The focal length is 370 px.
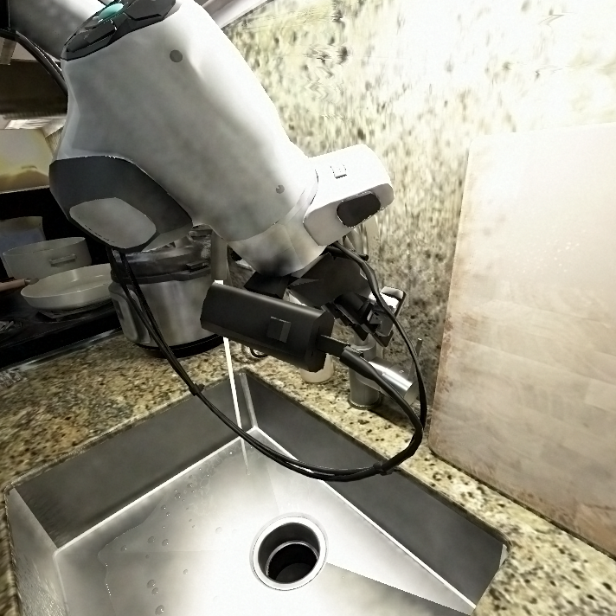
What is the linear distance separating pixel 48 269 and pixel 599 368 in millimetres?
1450

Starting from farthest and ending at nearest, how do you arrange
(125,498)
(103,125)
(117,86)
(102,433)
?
(125,498) → (102,433) → (103,125) → (117,86)

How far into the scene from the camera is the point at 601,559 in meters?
0.344

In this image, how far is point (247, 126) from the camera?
0.214m

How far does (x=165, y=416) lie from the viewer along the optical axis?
65.8cm

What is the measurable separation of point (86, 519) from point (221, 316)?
53.2 cm

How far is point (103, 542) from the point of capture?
59.4 cm

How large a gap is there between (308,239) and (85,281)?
1.146 meters

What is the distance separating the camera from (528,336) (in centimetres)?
36.9

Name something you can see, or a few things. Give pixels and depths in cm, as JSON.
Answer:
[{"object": "pale pan", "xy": [98, 279], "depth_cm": 119.2}]

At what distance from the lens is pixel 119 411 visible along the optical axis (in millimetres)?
651

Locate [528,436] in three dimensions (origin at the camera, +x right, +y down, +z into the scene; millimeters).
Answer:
(229, 134, 383)

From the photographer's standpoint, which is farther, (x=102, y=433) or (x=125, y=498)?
(x=125, y=498)

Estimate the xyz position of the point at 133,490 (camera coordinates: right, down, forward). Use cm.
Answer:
(-30.1, 31.4, 64.8)

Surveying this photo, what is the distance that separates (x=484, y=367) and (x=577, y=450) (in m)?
0.111

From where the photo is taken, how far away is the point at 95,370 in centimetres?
79.6

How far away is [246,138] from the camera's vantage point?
8.46 inches

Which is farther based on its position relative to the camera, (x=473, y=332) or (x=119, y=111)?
(x=473, y=332)
